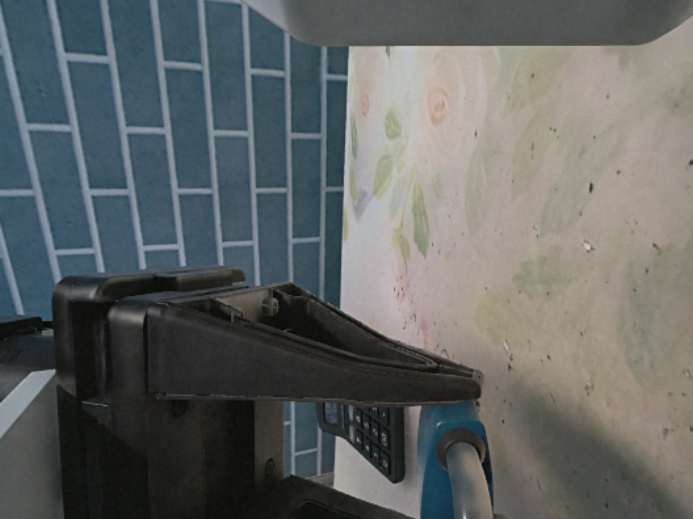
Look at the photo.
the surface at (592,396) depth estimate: 18.8 centimeters.
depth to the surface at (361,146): 46.8 centimeters.
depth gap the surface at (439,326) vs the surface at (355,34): 30.1 centimeters.
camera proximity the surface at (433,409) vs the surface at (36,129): The surface at (433,409).
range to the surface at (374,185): 43.8 centimeters.
